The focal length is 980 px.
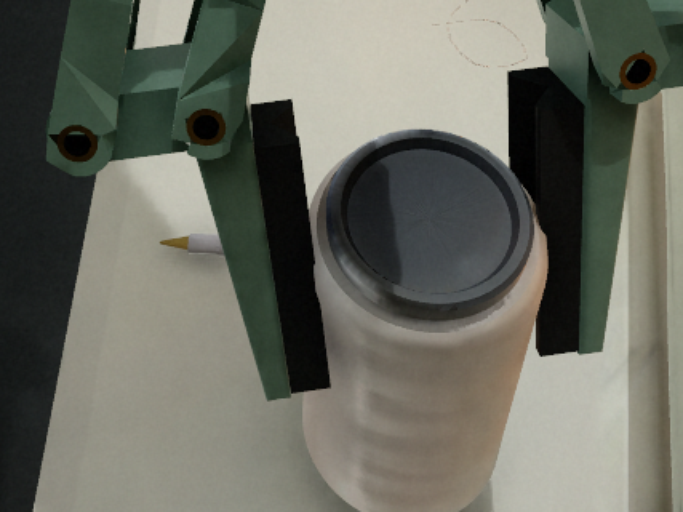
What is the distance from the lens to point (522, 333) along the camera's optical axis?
0.568 feet

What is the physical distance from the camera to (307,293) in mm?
173

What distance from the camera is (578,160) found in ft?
0.545

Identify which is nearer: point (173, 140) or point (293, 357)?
point (173, 140)

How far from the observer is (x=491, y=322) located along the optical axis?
6.43 inches

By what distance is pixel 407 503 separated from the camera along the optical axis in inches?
9.59

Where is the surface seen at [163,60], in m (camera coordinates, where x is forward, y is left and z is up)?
(0.164, 0.030, 0.033)

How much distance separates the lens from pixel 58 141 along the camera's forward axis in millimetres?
149

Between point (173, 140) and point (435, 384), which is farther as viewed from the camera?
point (435, 384)

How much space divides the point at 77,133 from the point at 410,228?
5.6 cm

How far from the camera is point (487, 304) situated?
0.161 metres

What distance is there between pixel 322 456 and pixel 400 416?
64 millimetres

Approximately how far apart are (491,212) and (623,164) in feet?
0.077

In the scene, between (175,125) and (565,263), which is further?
(565,263)

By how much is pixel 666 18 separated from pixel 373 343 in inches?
2.82

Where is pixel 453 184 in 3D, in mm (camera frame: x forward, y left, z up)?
(170, -19, 12)

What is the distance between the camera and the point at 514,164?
7.28 inches

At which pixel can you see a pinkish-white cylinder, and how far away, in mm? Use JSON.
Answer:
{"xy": [439, 341], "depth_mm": 163}
